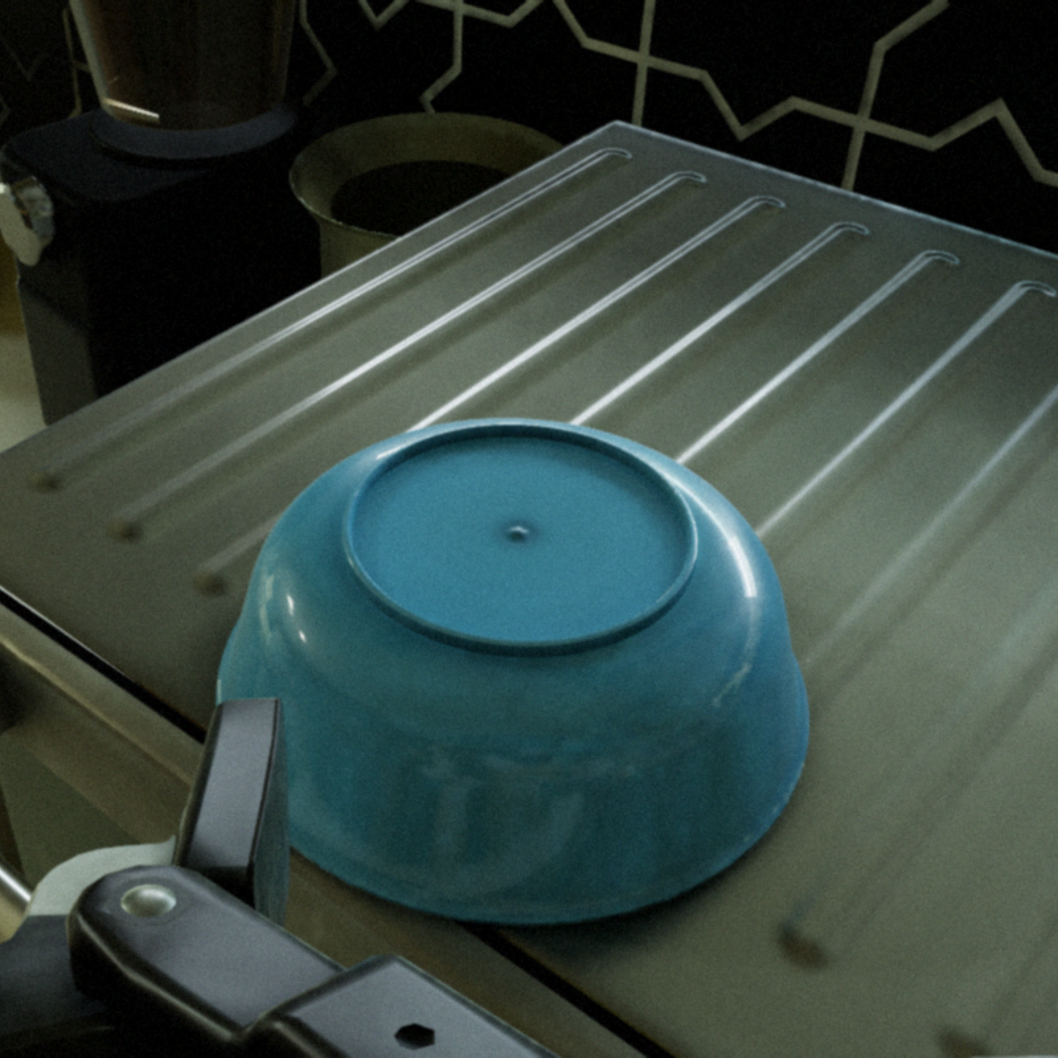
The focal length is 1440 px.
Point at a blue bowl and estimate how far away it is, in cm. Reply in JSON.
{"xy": [624, 650], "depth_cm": 24.2}
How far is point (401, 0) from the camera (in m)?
0.729
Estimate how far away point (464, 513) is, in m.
0.270
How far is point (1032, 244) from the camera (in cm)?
57.3
